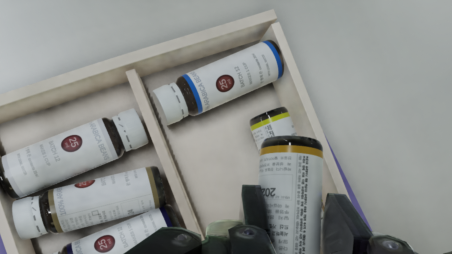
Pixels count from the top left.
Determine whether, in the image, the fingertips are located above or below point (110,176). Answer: below
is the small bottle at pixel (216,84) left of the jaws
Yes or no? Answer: yes
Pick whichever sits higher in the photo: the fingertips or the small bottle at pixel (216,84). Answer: the small bottle at pixel (216,84)
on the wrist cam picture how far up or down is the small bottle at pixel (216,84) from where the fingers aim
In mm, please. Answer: 33 mm up
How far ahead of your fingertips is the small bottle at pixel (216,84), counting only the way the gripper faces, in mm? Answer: 93 mm
